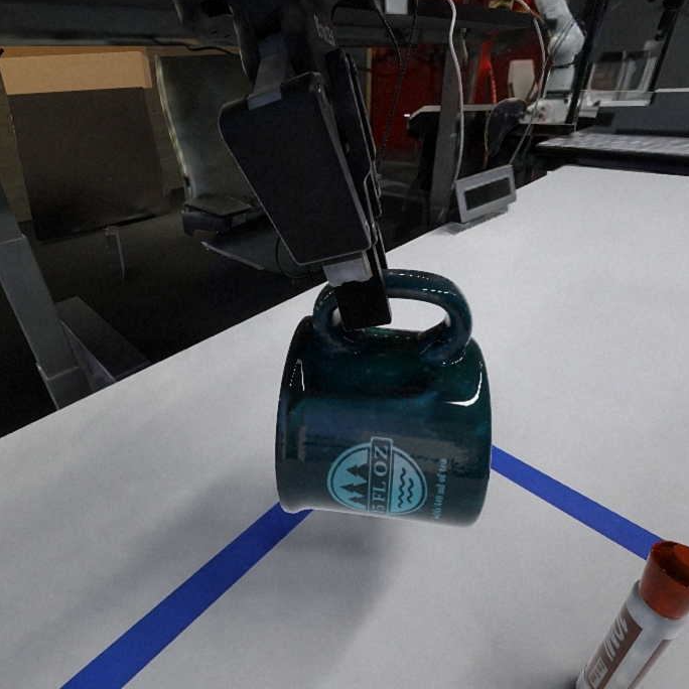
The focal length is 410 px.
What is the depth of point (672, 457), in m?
0.32
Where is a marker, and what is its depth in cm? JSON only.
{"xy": [624, 639], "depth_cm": 16.9}
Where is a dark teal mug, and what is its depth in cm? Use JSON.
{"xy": [401, 396], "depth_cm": 17.7}
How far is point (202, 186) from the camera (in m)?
1.34
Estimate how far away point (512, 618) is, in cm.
23.3
